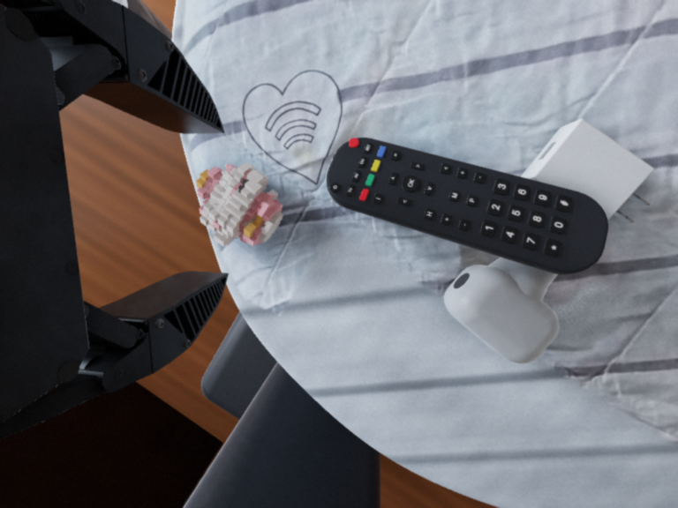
Which is the far one, the black remote control at (410, 201) or pixel (21, 463)?
pixel (21, 463)
How far is pixel (63, 441) from me, looking through this camera (mm)? Digits only.
829
Are the camera and pixel (600, 138) separated by more than 290 millimeters?
no
